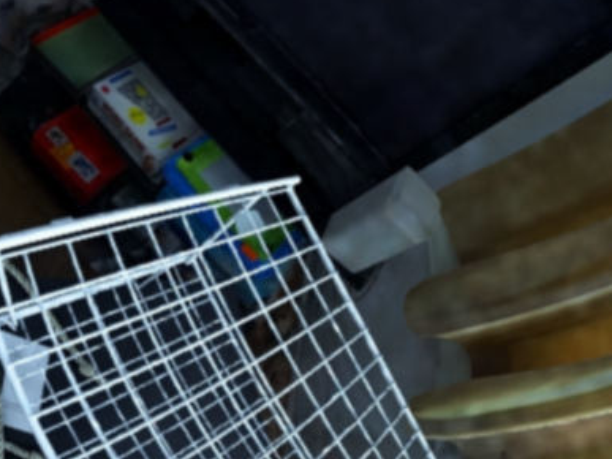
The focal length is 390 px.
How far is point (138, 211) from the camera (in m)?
0.203
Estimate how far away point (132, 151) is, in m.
0.794
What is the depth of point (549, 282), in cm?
38.0
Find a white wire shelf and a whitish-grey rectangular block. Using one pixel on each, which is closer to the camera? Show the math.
White wire shelf: pixel (249, 222), depth ≈ 28.1 cm
Whitish-grey rectangular block: pixel (361, 241), depth ≈ 69.0 cm
Comparison: 28.1 < 69.0
Answer: white wire shelf
